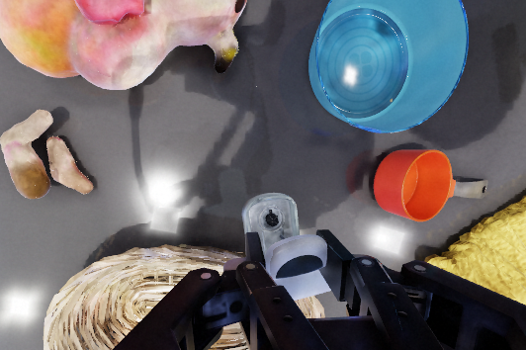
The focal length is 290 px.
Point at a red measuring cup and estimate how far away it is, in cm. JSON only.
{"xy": [410, 173], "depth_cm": 28.5}
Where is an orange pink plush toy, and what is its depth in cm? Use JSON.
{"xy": [69, 15], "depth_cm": 17.6}
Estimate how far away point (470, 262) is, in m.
0.282
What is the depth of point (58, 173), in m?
0.237
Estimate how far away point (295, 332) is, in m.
0.077
